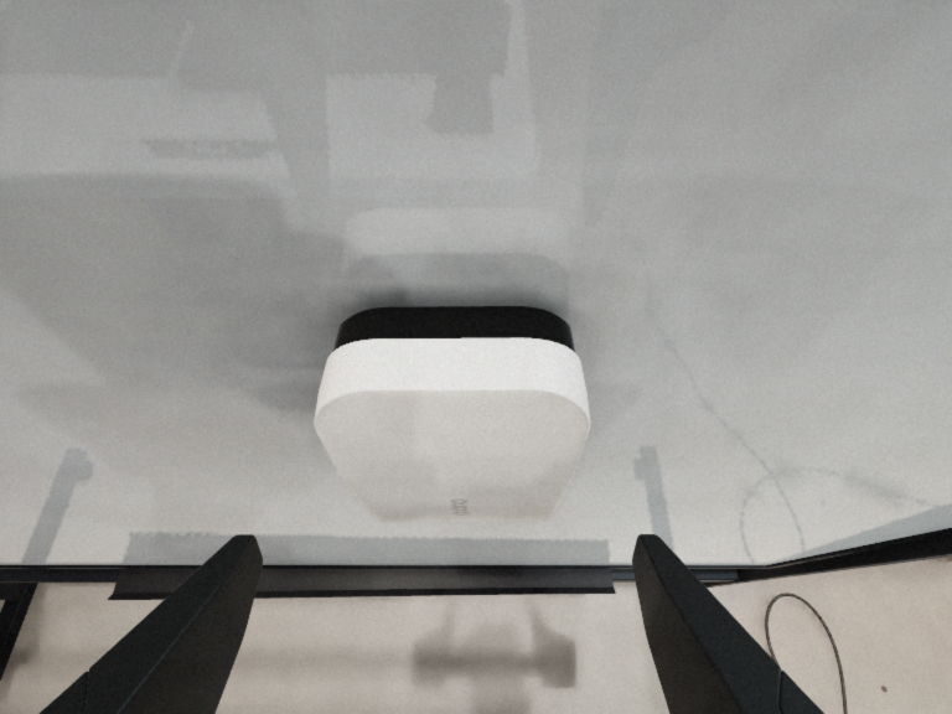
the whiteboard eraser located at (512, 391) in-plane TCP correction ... Right 1 centimetre / up 4 centimetres
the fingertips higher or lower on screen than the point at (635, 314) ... Lower
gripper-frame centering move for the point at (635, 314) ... Right 4 centimetres and up 4 centimetres
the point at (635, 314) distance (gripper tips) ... 7 centimetres
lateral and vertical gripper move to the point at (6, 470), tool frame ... Left 22 centimetres and down 7 centimetres
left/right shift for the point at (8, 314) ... Left 10 centimetres
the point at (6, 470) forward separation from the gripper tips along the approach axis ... 10 centimetres
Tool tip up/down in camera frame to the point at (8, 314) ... Up
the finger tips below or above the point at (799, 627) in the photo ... Above
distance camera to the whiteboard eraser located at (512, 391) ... 10 centimetres
